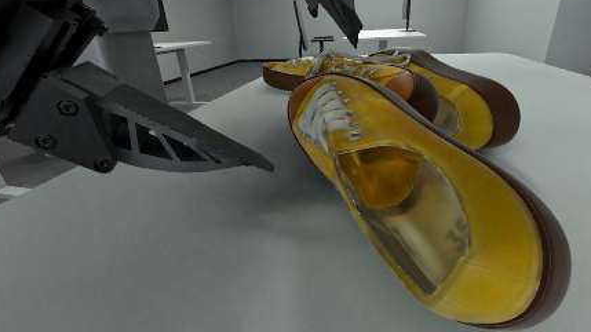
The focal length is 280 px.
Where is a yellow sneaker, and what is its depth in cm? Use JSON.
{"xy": [393, 154], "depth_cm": 14.2}
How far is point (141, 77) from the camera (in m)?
0.416
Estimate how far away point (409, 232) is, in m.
0.147
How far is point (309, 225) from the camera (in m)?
0.185
